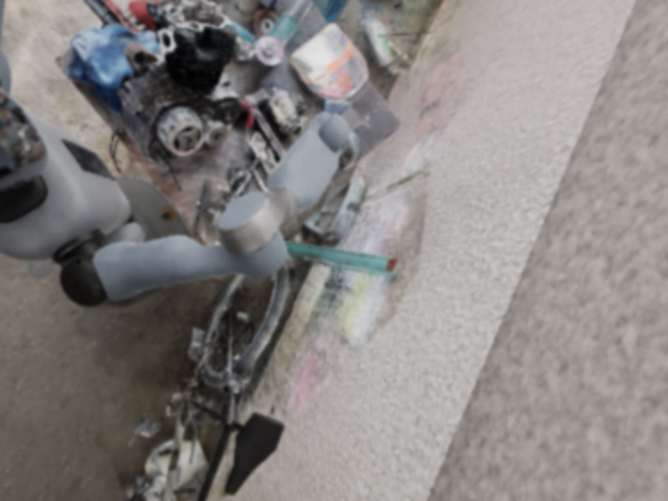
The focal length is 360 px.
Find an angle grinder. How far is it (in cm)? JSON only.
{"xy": [275, 43], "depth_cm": 113.5}
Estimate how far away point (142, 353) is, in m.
1.884
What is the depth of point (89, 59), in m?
1.031
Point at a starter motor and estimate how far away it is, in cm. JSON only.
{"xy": [287, 112], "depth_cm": 117.3}
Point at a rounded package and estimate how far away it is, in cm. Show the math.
Location: (314, 62)
Edge pixels: (309, 40), (352, 94)
Span in the image = √((352 − 309)² + (94 − 40)²) = 69 px
Physical span ≈ 22.7 cm
Distance from the camera = focal length × physical span ÷ span in the image = 360 × 22.7 ÷ 69 = 118.4 cm
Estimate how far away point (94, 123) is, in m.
1.805
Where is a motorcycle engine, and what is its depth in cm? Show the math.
Location: (188, 87)
Edge pixels: (126, 82), (232, 82)
Span in the image = 232 − 126 = 106 px
Physical span ≈ 28.6 cm
Distance from the camera = focal length × physical span ÷ span in the image = 360 × 28.6 ÷ 106 = 97.1 cm
